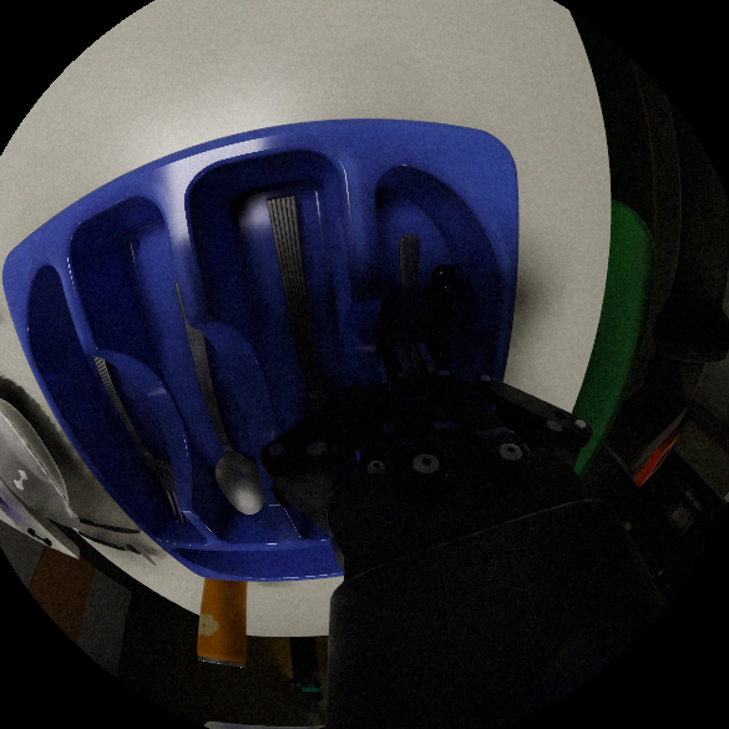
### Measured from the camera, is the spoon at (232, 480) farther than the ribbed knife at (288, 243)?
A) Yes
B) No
A

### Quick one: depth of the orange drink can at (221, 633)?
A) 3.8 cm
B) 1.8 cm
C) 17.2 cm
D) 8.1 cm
C

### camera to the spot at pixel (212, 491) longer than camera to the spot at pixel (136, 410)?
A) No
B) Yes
B

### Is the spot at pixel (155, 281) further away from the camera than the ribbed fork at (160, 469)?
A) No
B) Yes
A

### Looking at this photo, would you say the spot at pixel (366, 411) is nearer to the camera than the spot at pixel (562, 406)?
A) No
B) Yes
B

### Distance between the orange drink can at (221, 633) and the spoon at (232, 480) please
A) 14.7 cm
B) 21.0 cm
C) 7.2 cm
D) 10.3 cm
B

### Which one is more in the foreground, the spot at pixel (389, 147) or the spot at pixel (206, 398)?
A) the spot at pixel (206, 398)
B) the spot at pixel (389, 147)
B

